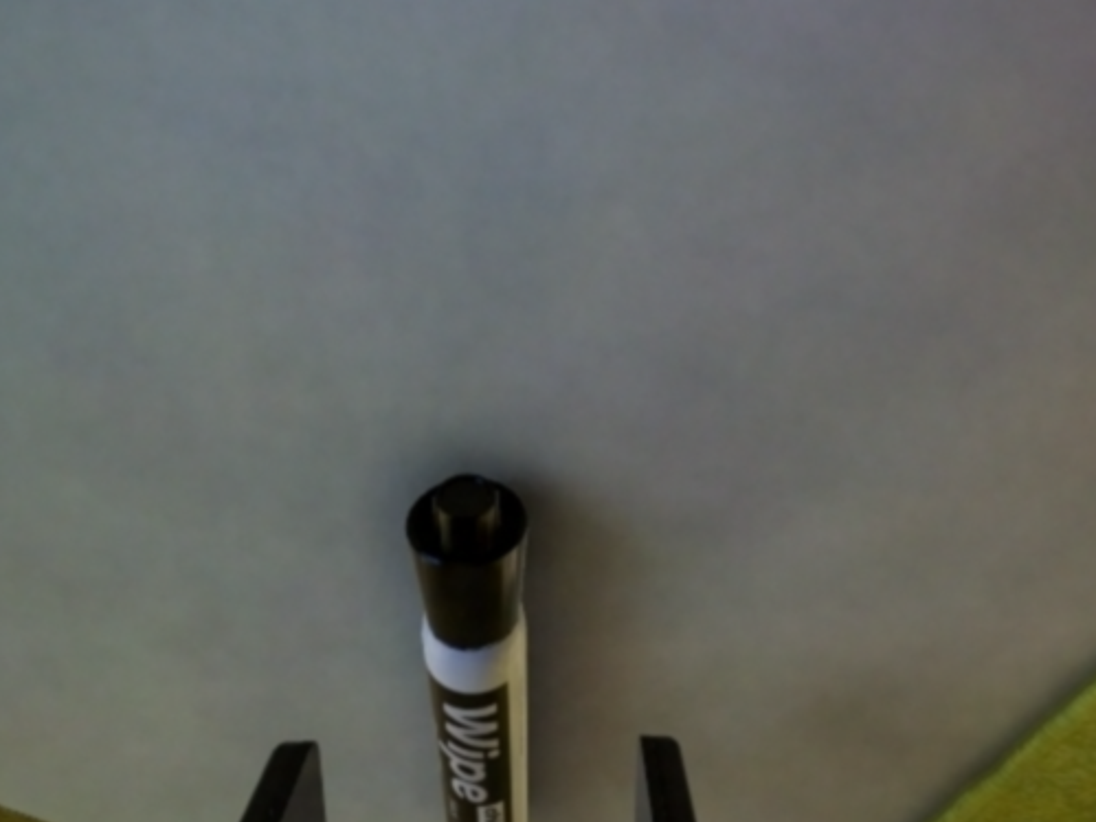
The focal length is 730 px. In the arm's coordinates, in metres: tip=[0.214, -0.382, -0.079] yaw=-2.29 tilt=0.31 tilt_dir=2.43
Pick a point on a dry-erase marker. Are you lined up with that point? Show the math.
Dry-erase marker: pixel (484, 704)
Going straight down, the gripper lands at: (484, 710)
Error right in the picture ~ 0.000 m
Error up in the picture ~ 0.001 m
Picture right, in the arm's axes = (cos(yaw), sin(yaw)) = (cos(-2.29), sin(-2.29)) = (-0.659, -0.752)
Picture up, in the arm's axes = (-sin(yaw), cos(yaw)) = (0.752, -0.659)
Move = error right * picture right + error up * picture up = 0.000 * (-0.659, -0.752) + 0.001 * (0.752, -0.659) = (0.001, -0.001) m
Goal = tip + move = (0.214, -0.382) + (0.001, -0.001) = (0.215, -0.383) m
Length of the move = sqrt(0.001**2 + (-0.001)**2) = 0.001 m
Lined up (within 0.02 m)? 0.001 < 0.02, so yes
